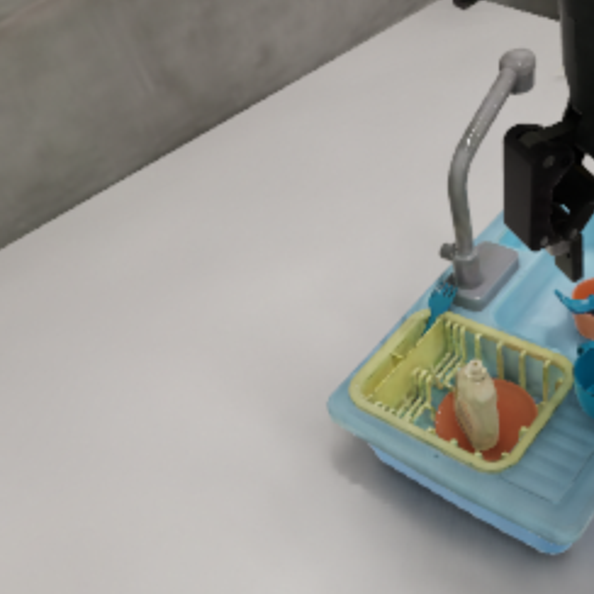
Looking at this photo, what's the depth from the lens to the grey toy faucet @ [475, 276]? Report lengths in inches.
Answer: Approximately 26.1 in
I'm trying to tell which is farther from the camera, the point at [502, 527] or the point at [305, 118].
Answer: The point at [305, 118]
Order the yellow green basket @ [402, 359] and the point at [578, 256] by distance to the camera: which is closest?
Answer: The point at [578, 256]
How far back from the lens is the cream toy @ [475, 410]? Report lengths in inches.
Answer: Approximately 22.4 in
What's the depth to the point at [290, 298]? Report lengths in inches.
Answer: Approximately 36.2 in
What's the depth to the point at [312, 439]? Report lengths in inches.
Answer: Approximately 29.1 in
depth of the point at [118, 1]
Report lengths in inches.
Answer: Approximately 45.3 in
